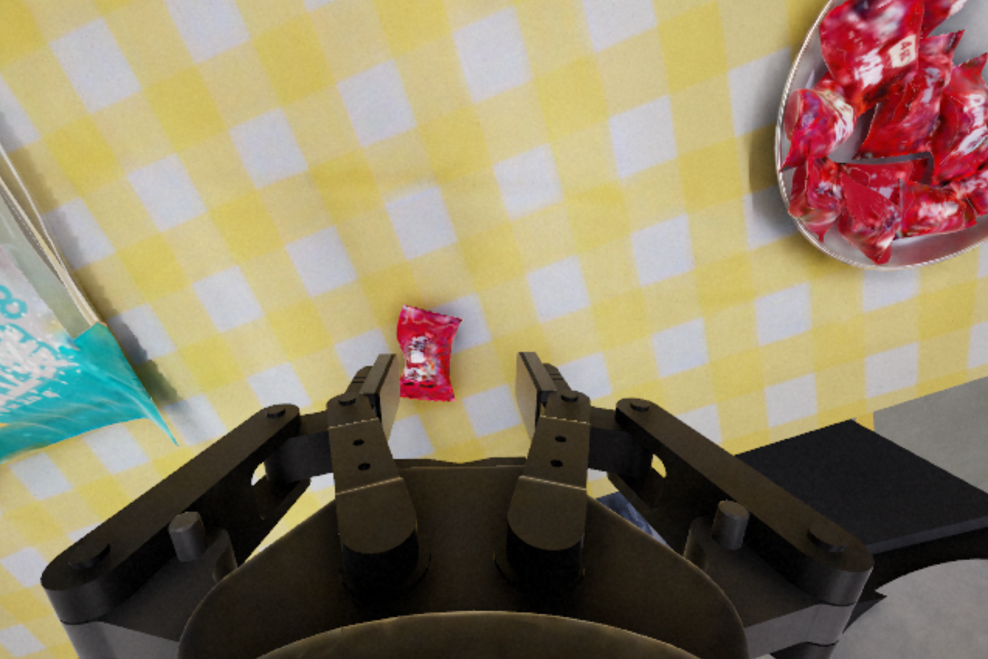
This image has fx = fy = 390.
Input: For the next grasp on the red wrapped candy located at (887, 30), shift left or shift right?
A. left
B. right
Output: B. right
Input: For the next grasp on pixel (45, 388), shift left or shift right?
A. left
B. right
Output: A. left
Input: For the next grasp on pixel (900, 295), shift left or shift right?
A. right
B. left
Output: A. right
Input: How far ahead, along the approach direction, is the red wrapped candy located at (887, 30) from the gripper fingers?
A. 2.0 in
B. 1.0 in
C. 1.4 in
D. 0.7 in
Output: C. 1.4 in
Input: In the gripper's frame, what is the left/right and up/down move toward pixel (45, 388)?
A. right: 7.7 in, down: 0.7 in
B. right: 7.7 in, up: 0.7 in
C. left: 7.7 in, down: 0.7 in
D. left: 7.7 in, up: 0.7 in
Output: C. left: 7.7 in, down: 0.7 in
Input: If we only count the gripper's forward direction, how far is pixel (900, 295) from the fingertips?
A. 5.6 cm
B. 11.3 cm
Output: A. 5.6 cm
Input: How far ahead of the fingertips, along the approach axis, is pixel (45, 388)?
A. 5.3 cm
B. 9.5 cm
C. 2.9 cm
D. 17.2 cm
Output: C. 2.9 cm
